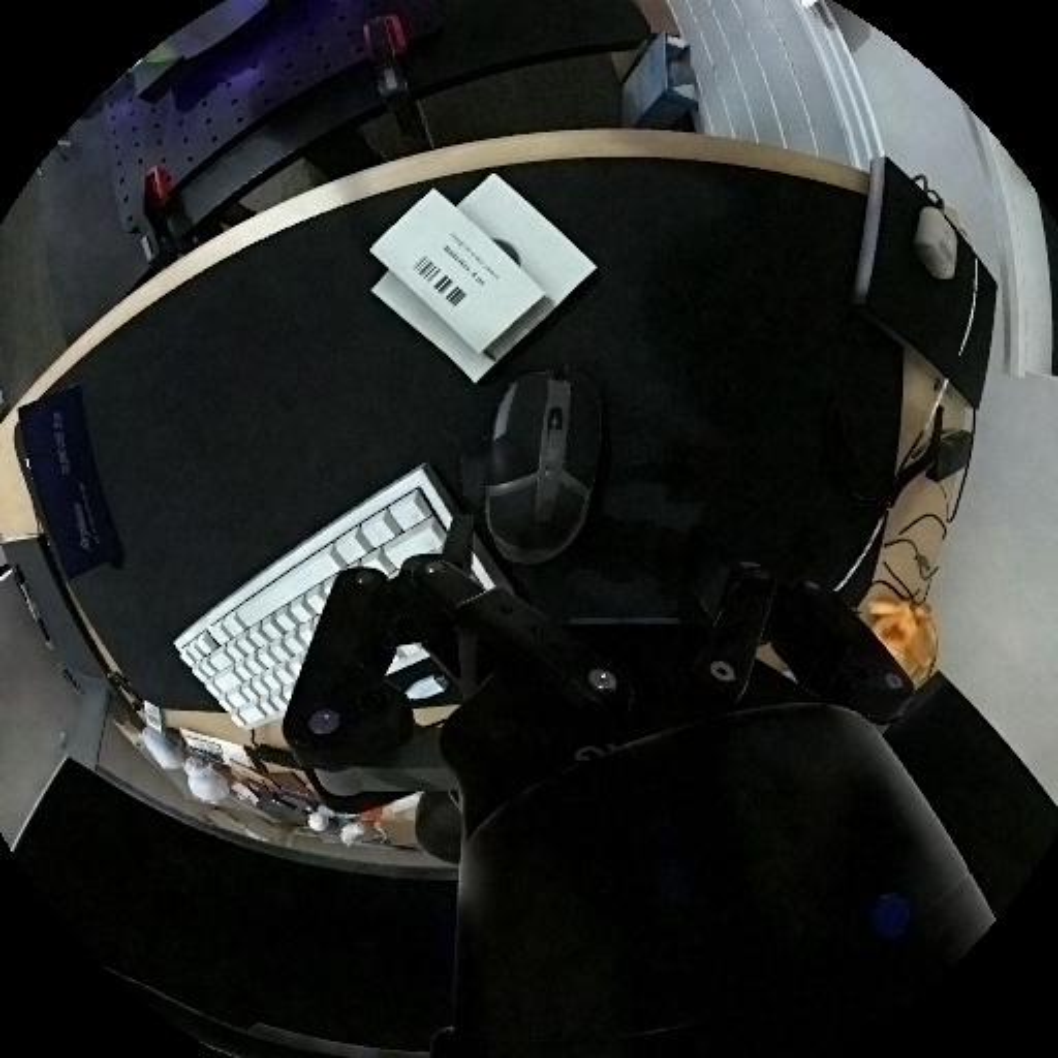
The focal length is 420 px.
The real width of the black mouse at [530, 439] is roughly 0.068 m.
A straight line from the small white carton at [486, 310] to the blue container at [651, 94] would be 0.825 m long.
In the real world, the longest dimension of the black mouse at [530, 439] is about 0.107 m.
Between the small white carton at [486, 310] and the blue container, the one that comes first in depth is the small white carton.
